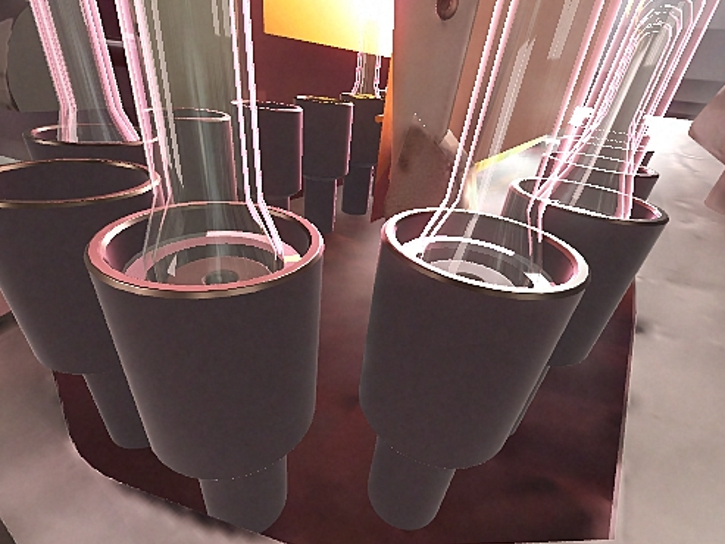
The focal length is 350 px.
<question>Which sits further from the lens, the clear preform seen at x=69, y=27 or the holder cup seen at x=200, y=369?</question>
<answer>clear preform</answer>
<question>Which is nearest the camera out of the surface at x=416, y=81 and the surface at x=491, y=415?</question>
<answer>surface at x=491, y=415</answer>
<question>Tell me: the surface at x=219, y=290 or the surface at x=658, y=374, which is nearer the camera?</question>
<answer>surface at x=219, y=290</answer>
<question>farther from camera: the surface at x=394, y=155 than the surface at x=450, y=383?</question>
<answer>yes</answer>
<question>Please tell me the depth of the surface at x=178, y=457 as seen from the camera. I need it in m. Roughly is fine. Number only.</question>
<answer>0.06</answer>
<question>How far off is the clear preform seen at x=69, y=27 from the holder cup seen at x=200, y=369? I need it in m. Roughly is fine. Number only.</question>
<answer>0.11</answer>
